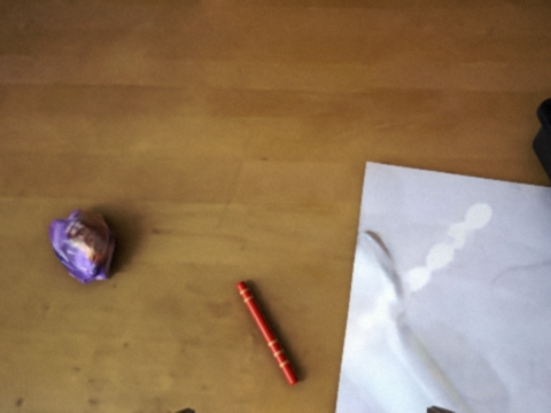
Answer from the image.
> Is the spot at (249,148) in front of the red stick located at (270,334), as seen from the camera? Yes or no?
no
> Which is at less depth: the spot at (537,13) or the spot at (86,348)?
the spot at (86,348)
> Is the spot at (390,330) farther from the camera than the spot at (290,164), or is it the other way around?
the spot at (290,164)
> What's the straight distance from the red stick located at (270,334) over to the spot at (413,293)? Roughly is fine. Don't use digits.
eleven centimetres
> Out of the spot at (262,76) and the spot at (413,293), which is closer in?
the spot at (413,293)
